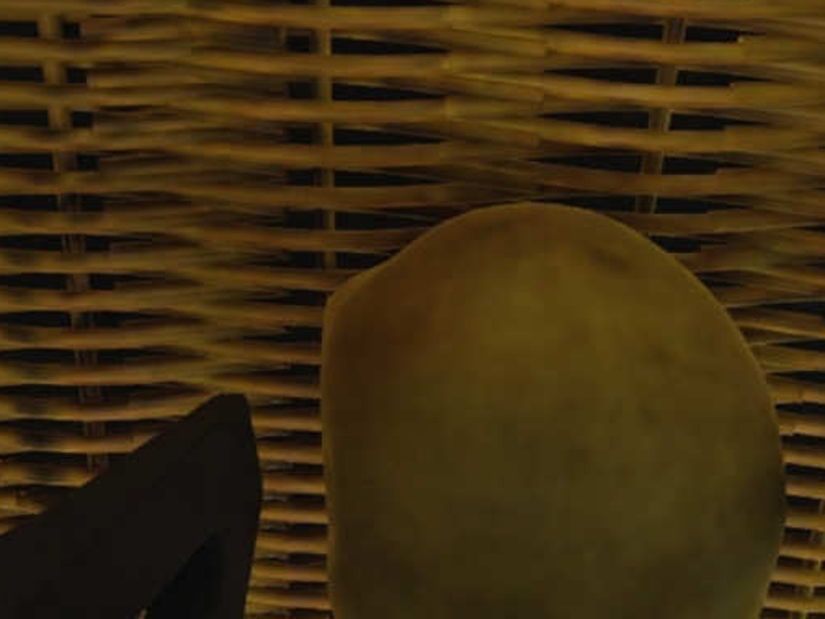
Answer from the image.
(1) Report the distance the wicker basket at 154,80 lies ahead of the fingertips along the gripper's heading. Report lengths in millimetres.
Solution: 25 mm
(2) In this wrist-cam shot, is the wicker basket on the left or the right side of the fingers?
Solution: left
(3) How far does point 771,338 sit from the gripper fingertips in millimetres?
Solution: 42 mm
